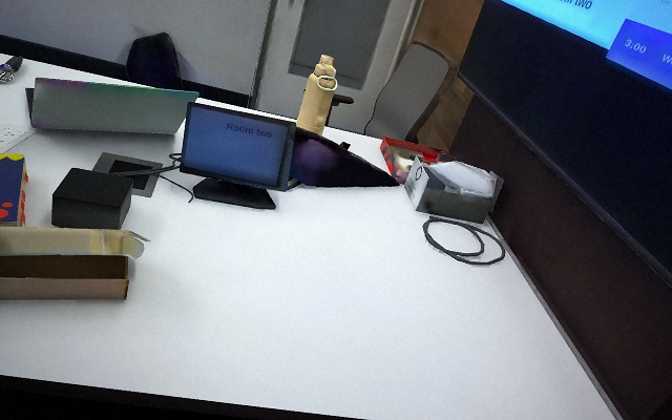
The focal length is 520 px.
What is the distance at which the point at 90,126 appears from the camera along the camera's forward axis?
128.9 centimetres

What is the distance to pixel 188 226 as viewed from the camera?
1090mm

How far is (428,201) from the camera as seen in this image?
144.1 centimetres

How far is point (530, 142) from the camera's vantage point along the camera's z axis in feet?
4.142

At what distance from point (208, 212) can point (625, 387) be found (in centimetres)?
90.3

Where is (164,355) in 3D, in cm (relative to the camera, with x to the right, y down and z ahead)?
(-26.2, 22.2, 79.1)

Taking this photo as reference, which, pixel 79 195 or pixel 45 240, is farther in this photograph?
pixel 79 195

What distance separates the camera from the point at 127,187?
3.363 ft

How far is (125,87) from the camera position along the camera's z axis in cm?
115.5

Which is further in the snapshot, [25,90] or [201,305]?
[25,90]

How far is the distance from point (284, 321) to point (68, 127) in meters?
0.773

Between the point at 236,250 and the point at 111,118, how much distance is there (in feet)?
1.661

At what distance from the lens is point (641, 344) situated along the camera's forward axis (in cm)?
94.6

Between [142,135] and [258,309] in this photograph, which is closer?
[258,309]

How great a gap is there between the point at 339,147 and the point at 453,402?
30.47 inches

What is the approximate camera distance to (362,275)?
43.99 inches

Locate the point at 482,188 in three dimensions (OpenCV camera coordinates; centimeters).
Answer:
(41.6, -6.1, 147.3)
